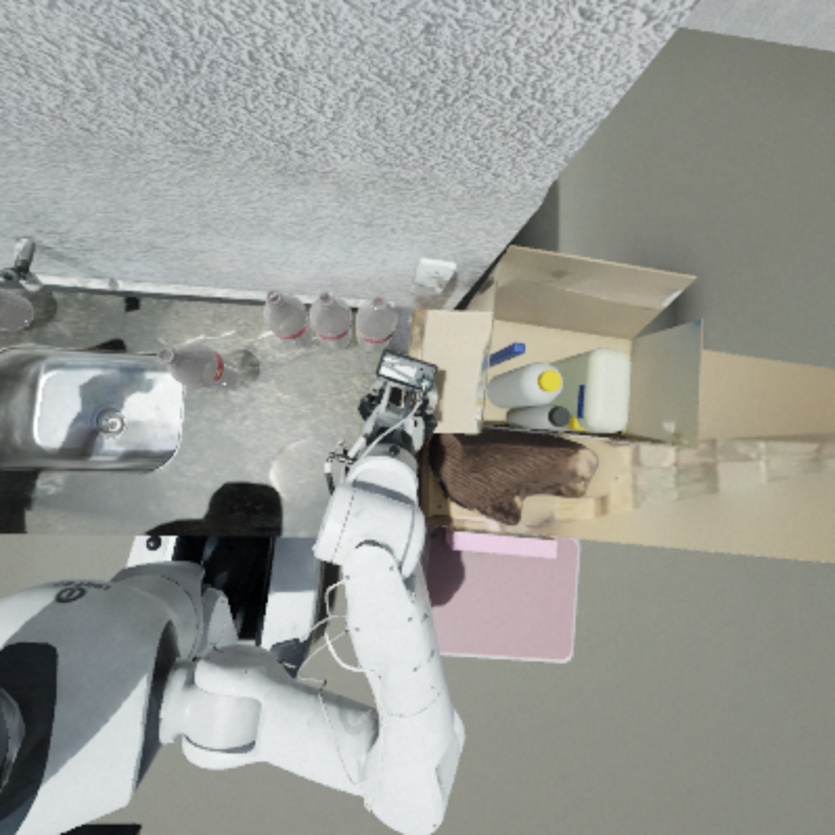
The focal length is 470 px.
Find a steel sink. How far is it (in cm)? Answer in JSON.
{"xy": [86, 423], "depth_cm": 117.6}
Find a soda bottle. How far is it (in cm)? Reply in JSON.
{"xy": [187, 367], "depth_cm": 82.2}
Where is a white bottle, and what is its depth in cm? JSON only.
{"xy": [517, 390], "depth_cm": 88.6}
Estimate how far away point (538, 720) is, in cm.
192.7
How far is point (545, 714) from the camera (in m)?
1.933
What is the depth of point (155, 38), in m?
0.370
